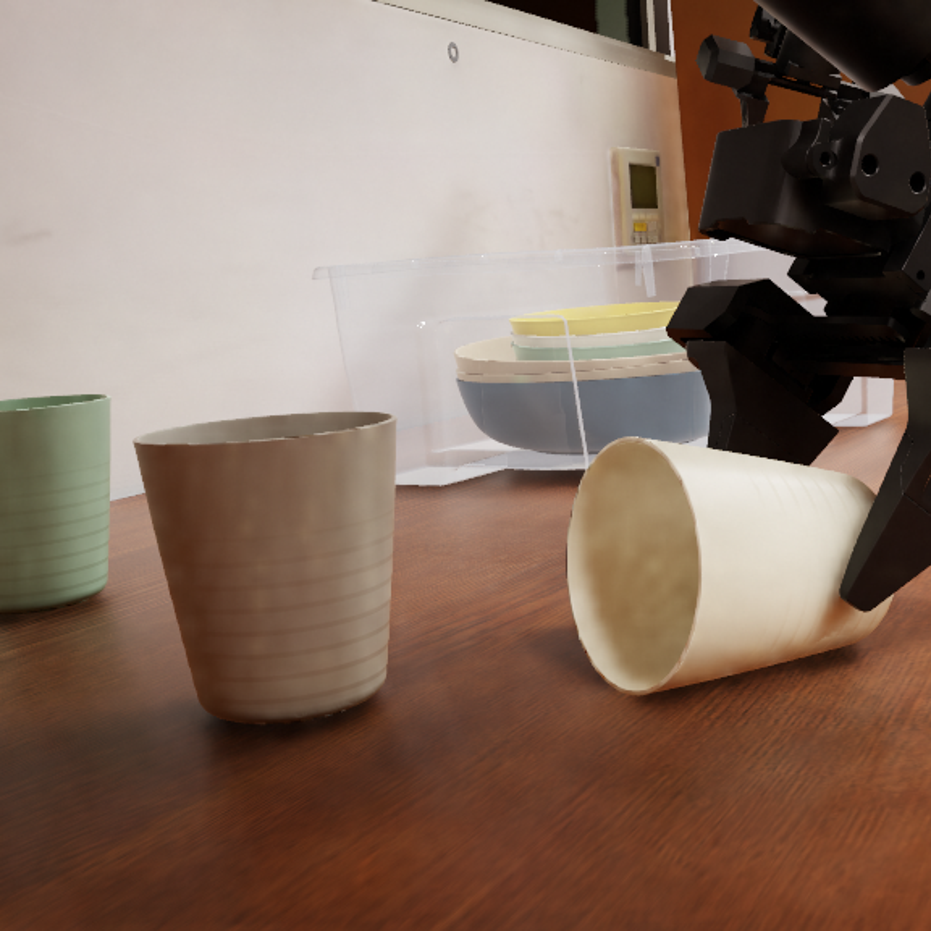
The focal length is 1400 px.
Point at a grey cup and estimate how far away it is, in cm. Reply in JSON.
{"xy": [254, 585], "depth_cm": 38.8}
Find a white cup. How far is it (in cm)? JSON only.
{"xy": [724, 602], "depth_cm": 38.8}
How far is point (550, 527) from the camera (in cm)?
69.5
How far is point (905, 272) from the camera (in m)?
0.419
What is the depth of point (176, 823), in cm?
33.7
